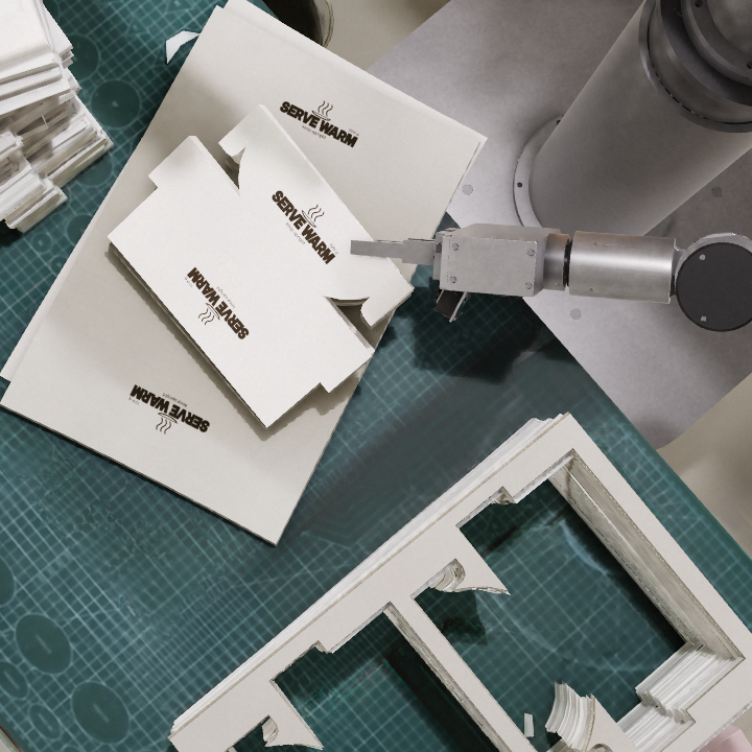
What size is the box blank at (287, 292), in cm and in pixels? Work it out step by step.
Physical size ≈ 24.1 cm
Opposite edges: (171, 153), (353, 371)
Apparent size = √((353 - 171)² + (371 - 153)²) = 284 px
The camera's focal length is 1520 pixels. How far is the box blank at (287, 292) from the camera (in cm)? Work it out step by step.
Depth = focal length × physical size / apparent size = 1520 × 24.1 / 284 = 129.0 cm
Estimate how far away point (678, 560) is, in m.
1.215
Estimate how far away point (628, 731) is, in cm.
130.3
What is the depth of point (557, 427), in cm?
122.2
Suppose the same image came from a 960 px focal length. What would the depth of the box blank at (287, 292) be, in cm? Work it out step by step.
Depth = focal length × physical size / apparent size = 960 × 24.1 / 284 = 81.5 cm
